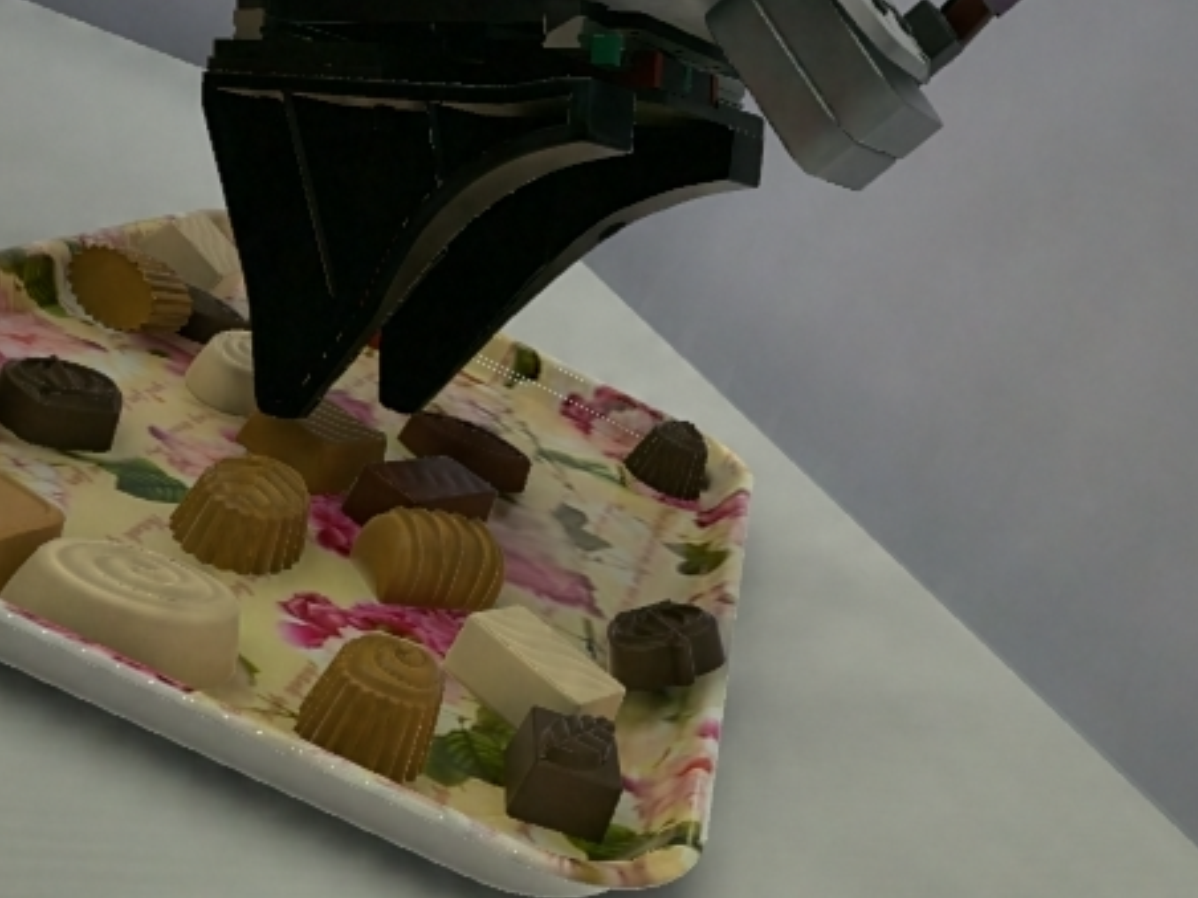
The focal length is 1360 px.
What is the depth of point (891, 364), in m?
0.641
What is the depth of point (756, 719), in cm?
35.2
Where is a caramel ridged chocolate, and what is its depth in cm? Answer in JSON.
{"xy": [382, 552], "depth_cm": 30.7}
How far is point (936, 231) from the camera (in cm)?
64.0
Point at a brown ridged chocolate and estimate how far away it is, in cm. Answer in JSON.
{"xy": [242, 507], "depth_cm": 28.6}
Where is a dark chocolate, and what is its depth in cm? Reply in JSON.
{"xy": [653, 642], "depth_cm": 31.5}
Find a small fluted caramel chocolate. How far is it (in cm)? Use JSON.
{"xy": [131, 295], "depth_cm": 37.3}
